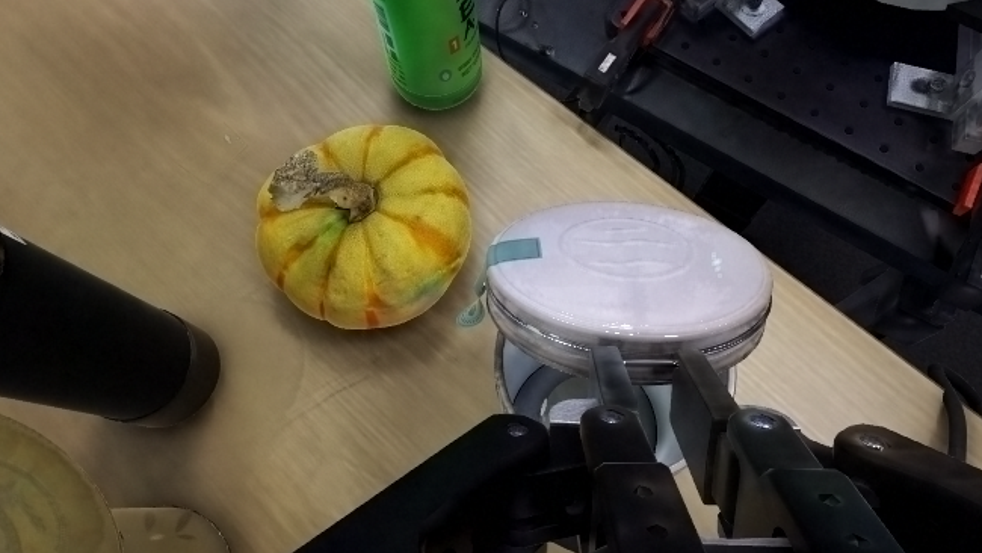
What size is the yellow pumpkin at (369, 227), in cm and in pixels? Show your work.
Real size ≈ 12.3 cm
Opposite edges: (257, 227), (471, 227)
Size in the image = 471 - 257 = 214 px
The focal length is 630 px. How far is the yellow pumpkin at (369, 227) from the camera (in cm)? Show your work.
Depth = focal length × real size / size in the image = 630 × 12.3 / 214 = 36.2 cm
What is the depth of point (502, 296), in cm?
19.2
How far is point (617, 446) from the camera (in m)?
0.113
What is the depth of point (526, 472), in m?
0.113
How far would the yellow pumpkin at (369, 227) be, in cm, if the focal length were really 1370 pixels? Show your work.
Depth = focal length × real size / size in the image = 1370 × 12.3 / 214 = 78.7 cm
